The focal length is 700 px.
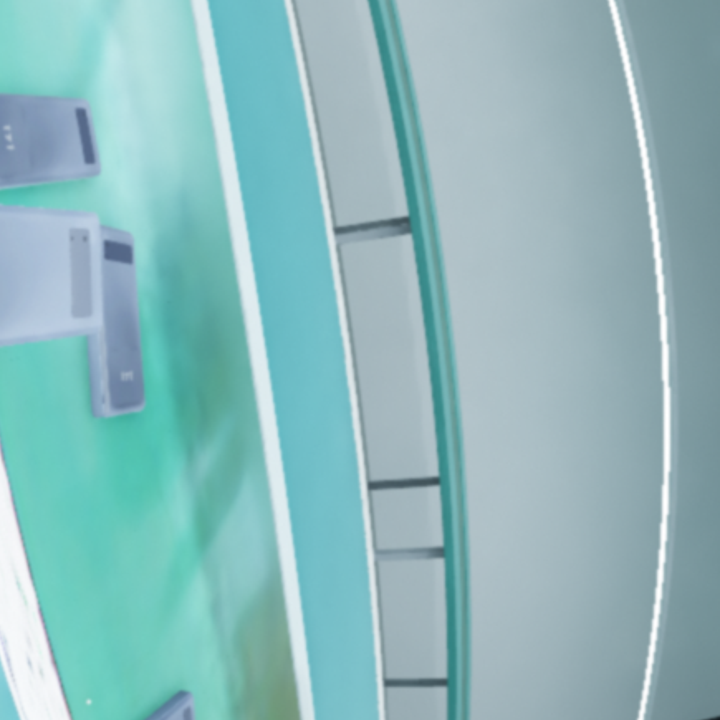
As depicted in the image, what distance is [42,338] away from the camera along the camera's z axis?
0.742 ft

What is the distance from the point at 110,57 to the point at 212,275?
0.677 feet

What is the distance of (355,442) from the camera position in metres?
1.065

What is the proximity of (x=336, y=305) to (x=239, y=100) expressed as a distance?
400 millimetres

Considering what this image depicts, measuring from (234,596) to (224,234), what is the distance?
12.41 inches

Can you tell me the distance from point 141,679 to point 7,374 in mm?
230

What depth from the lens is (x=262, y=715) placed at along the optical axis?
622 mm

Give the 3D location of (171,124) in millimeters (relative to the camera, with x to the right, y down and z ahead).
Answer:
(-144, -182, 509)

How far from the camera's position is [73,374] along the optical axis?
36.2 cm

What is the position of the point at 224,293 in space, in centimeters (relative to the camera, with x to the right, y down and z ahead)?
(-11.6, -5.6, 59.2)

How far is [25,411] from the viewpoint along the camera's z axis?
318 mm

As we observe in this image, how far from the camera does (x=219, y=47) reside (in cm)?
62.7

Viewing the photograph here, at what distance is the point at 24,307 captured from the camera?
0.214 m

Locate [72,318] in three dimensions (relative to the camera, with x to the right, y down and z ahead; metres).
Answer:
(-0.103, -0.013, 0.239)

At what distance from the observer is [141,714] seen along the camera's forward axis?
40.8cm

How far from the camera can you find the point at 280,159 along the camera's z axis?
0.798m
